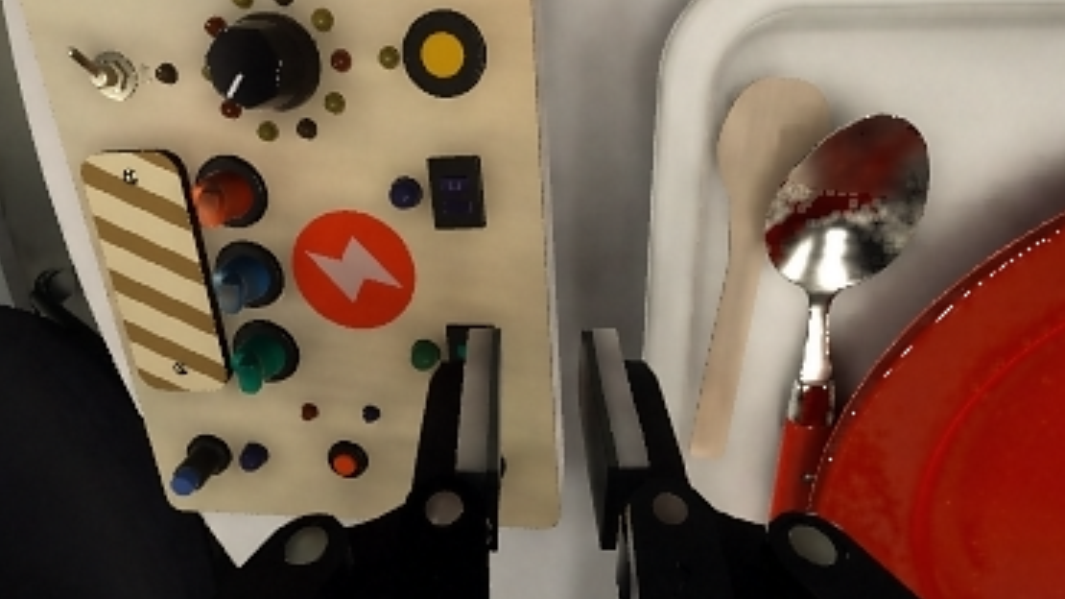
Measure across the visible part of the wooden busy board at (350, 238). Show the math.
Actual size: about 14.6 cm
Edges: (98, 262), (552, 219)
Apparent size = sqrt((552 - 98)^2 + (262 - 219)^2) = 456 px
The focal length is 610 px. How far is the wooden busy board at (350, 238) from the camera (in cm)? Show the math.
Distance from the camera = focal length * actual size / apparent size = 610 * 14.6 / 456 = 19.5 cm
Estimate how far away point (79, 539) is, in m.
0.67
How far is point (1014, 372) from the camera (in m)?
0.19
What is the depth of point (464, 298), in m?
0.19
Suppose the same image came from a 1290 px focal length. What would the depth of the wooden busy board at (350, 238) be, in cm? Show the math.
Distance from the camera = focal length * actual size / apparent size = 1290 * 14.6 / 456 = 41.3 cm
